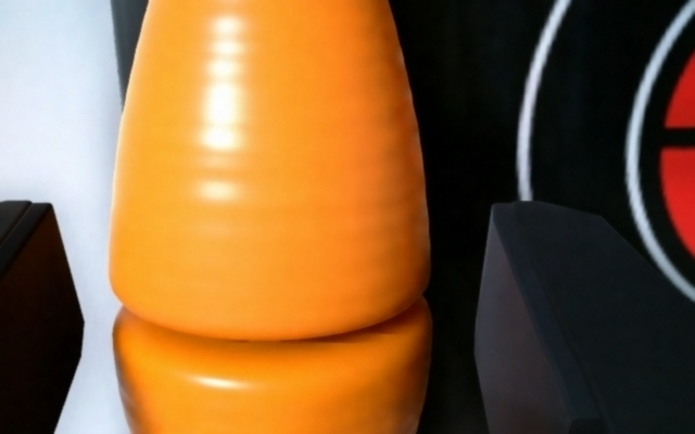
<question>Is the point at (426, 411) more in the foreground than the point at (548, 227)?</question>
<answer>Nope.</answer>
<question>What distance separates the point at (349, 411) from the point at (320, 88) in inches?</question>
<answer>About 1.2 inches.</answer>
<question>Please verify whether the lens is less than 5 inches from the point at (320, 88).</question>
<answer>Yep.</answer>
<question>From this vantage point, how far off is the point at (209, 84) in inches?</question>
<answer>About 2.6 inches.</answer>
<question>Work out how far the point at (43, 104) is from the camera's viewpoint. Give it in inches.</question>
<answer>About 4.0 inches.</answer>
